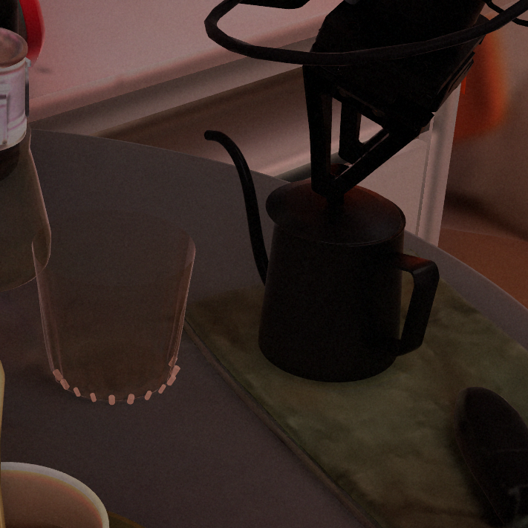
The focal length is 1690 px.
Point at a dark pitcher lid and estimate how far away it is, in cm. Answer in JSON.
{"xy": [339, 226], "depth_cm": 90.2}
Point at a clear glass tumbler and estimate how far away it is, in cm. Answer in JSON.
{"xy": [128, 273], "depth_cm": 94.3}
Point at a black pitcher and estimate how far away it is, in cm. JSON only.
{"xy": [308, 320], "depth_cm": 91.7}
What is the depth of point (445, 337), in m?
0.993
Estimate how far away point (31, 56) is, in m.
1.359
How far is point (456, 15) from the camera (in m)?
0.824
